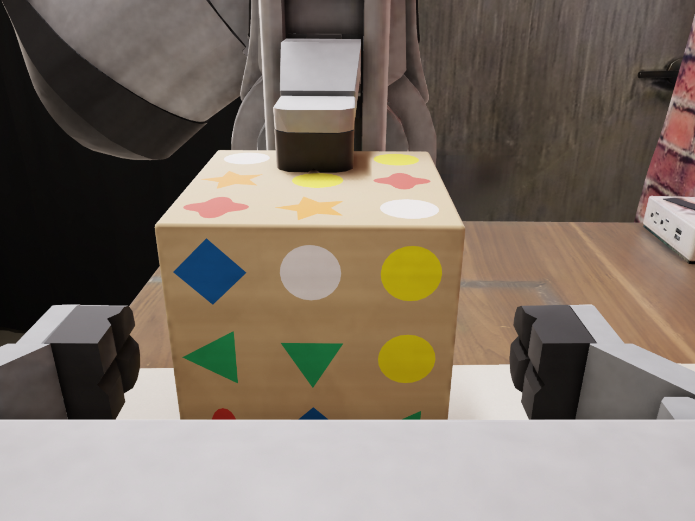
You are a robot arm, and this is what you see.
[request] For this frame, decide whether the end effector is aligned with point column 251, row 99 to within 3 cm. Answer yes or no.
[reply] no
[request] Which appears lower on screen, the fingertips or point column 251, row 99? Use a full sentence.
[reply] In the 2D image, the fingertips appear lower than point column 251, row 99.
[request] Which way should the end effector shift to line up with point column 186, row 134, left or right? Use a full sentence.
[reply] Relative to the end effector, point column 186, row 134 falls on the left.
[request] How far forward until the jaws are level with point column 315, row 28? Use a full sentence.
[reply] For the fingertips to be even with point column 315, row 28, the arm must advance 7.4 cm.
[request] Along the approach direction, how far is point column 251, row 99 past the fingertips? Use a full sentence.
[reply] The forward offset of point column 251, row 99 from the gripper's fingertips along the gripper's pointing direction is 14.3 cm.
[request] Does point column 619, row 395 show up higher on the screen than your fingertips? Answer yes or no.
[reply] No.
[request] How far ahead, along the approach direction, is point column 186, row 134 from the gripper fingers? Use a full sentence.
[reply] The gripper's remaining advance to be level with point column 186, row 134 is 22.5 cm.
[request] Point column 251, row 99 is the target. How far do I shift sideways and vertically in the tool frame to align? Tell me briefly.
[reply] Move 3.5 cm left and 2.6 cm up.
